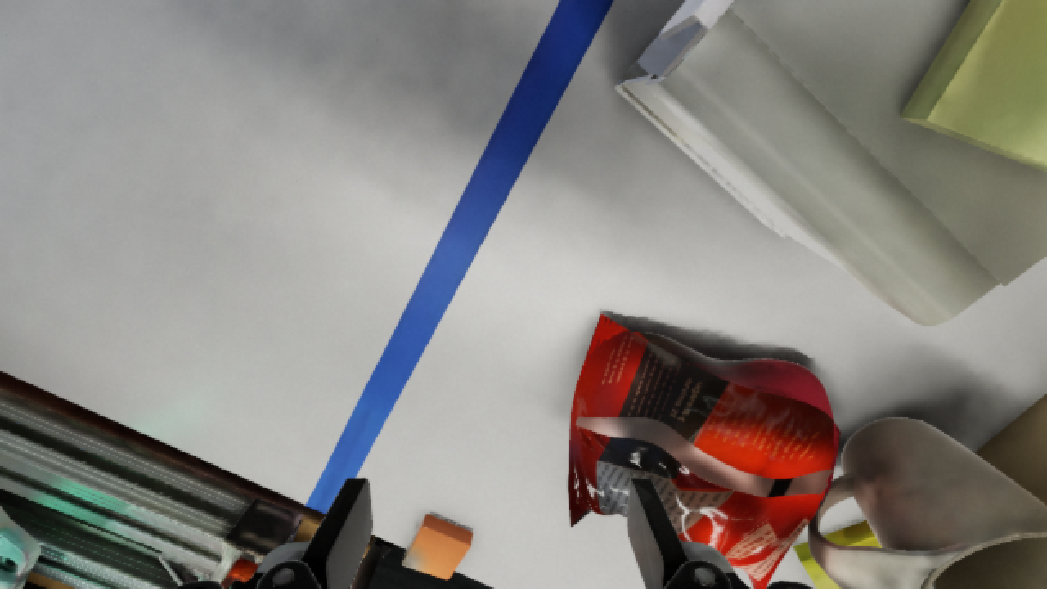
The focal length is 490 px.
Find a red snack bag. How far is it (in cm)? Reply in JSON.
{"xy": [655, 401], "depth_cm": 27.7}
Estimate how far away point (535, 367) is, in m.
0.323
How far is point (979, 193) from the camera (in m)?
0.132
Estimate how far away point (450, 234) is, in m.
0.292
